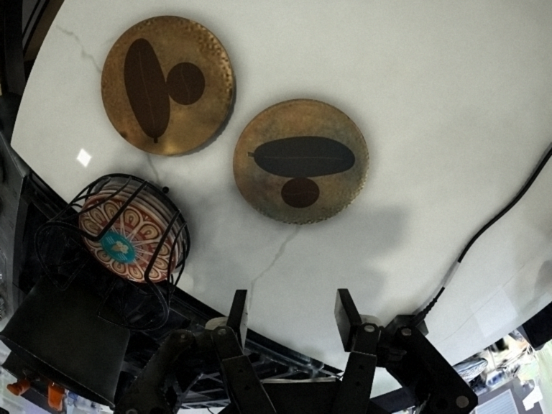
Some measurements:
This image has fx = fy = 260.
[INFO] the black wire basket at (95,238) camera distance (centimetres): 13
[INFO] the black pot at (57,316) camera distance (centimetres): 19
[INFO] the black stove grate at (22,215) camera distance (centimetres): 19
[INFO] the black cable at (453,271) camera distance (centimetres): 25
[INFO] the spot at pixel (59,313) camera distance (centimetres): 19
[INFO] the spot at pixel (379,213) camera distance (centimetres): 22
